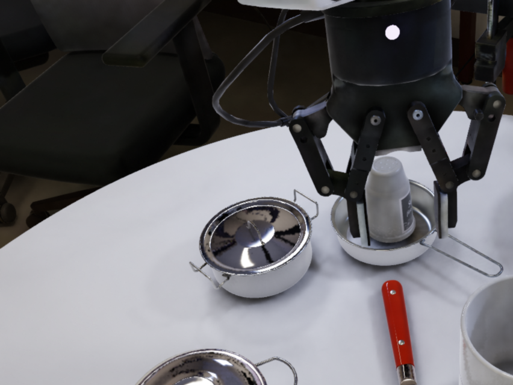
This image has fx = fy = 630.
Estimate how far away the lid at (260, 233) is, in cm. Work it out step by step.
Physical size: about 9.9 cm
Edge pixels: (200, 254), (308, 218)
Size in the image = sqrt((308 - 200)^2 + (254 - 218)^2) = 114 px
Distance = focal length * physical size / size in the image = 630 * 9.9 / 114 = 54.7 cm
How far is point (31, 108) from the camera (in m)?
1.505
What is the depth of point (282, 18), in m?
0.508
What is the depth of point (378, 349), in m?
0.488
